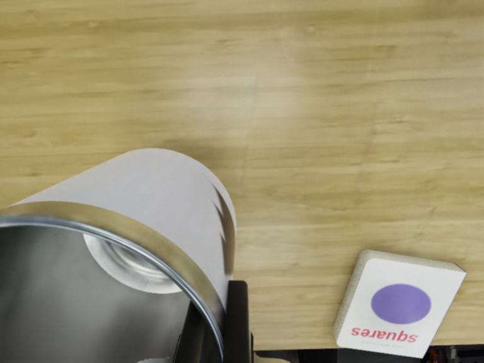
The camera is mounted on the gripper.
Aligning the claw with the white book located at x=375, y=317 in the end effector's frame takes 12.8cm to the right and 11.9cm down.
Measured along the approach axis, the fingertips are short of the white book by 11.0cm.
